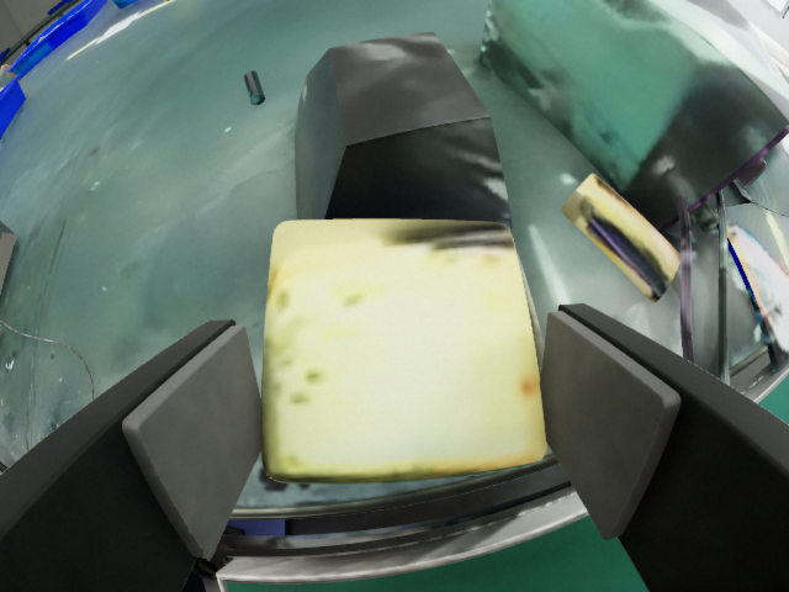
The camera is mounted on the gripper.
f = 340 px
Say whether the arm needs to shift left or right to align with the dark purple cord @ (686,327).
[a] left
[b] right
b
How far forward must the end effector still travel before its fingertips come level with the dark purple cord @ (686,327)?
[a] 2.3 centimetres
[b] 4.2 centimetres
b
